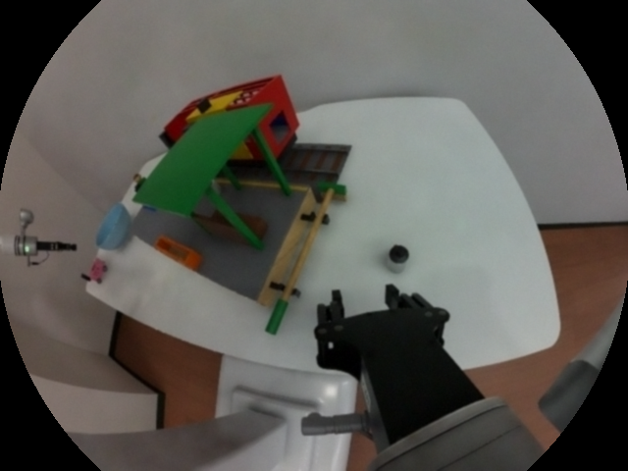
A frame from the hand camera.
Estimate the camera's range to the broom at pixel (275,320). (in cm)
23.0 centimeters
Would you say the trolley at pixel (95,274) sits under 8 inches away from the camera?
No
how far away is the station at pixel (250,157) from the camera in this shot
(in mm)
357 millimeters
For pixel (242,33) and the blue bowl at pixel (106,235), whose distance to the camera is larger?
The blue bowl at pixel (106,235)
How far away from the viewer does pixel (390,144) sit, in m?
0.380 meters
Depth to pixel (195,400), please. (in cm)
85.6 centimeters
